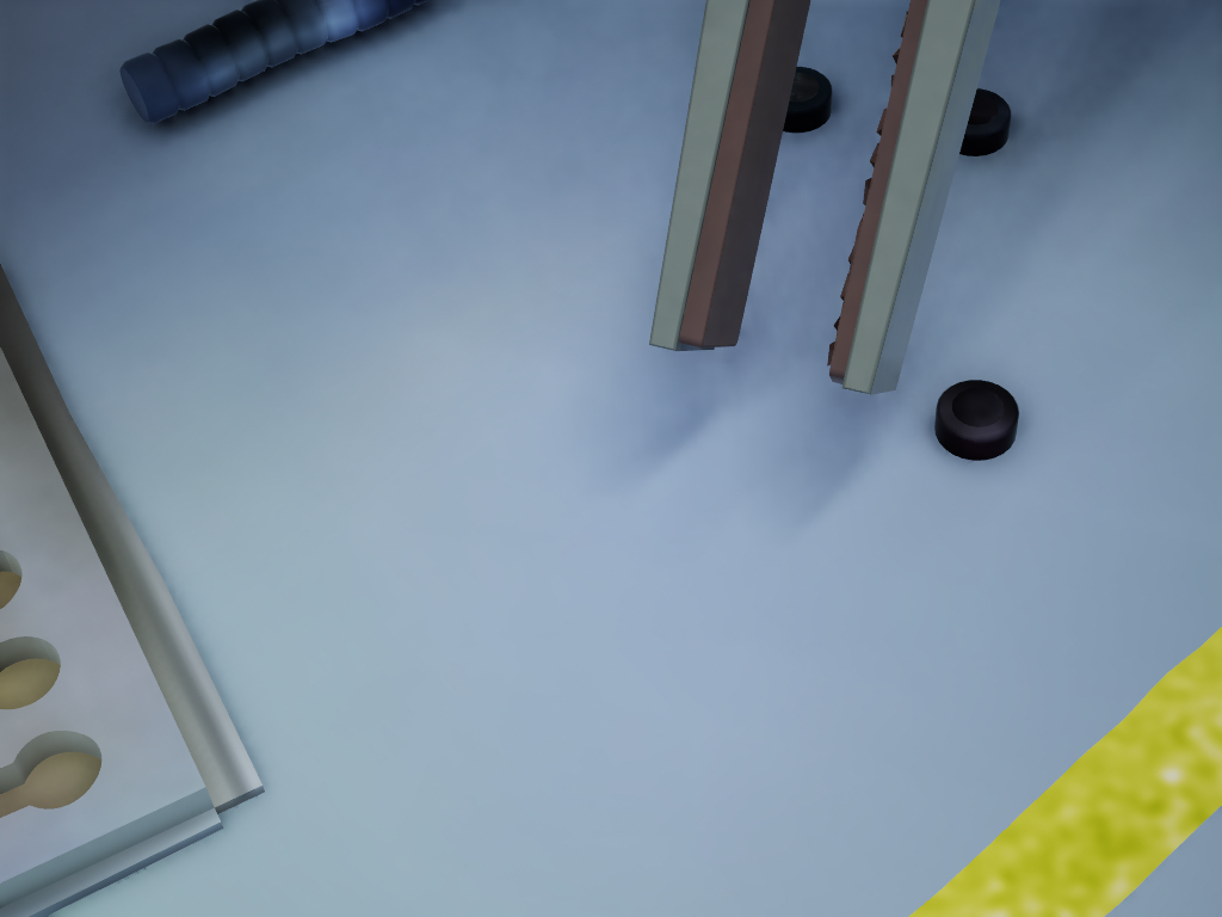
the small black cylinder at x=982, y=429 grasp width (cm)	1
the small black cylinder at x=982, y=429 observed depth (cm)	27
